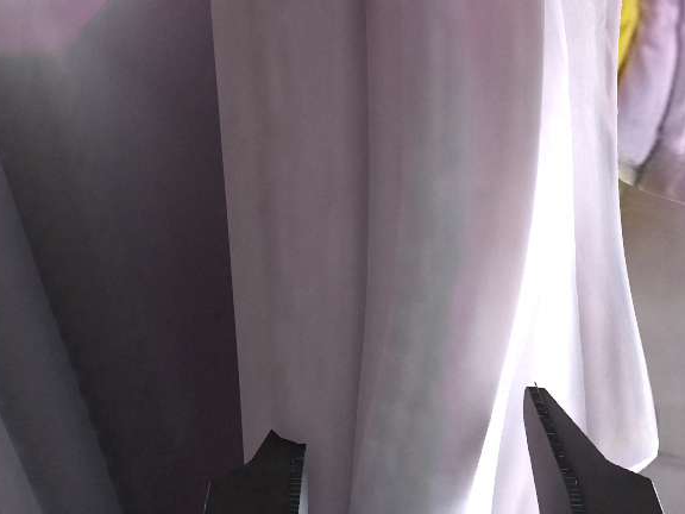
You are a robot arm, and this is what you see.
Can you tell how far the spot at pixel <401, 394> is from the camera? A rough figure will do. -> approx. 0.13 m
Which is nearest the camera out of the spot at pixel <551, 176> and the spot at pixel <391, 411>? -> the spot at pixel <391, 411>
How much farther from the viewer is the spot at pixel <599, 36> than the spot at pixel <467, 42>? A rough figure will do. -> approx. 0.25 m
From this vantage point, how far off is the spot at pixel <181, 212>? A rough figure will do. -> approx. 0.20 m
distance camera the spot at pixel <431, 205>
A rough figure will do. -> approx. 0.12 m
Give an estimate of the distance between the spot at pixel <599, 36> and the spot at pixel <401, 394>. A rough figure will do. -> approx. 0.28 m
